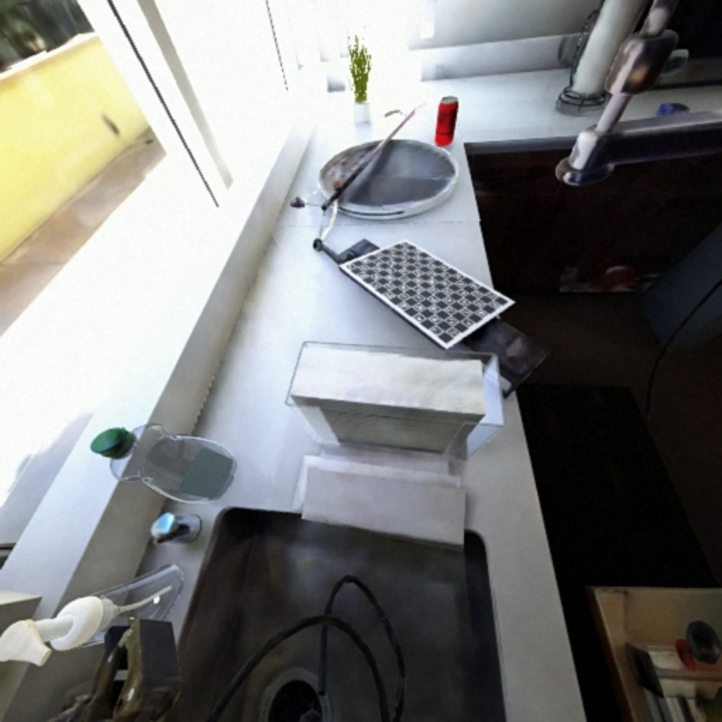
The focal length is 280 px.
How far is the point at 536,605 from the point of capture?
14.24 inches

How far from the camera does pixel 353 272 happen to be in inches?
22.88

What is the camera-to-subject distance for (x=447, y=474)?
0.449 metres

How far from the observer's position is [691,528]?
1069mm

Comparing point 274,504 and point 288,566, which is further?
point 288,566

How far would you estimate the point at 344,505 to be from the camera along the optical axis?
0.420 m

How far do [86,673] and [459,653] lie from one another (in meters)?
0.523

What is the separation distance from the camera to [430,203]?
31.53 inches

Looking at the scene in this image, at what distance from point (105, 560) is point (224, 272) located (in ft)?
1.701

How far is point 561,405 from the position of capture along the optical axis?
1356mm

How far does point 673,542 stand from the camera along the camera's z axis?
1052 mm

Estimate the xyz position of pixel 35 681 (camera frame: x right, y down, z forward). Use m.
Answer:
(-0.350, 0.345, 0.303)

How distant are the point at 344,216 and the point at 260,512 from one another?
812mm

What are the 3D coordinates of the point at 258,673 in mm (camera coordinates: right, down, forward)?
(-172, 526, 475)

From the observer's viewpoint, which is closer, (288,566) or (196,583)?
(196,583)

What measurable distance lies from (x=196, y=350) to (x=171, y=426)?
0.143m

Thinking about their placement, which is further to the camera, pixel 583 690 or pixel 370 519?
pixel 583 690
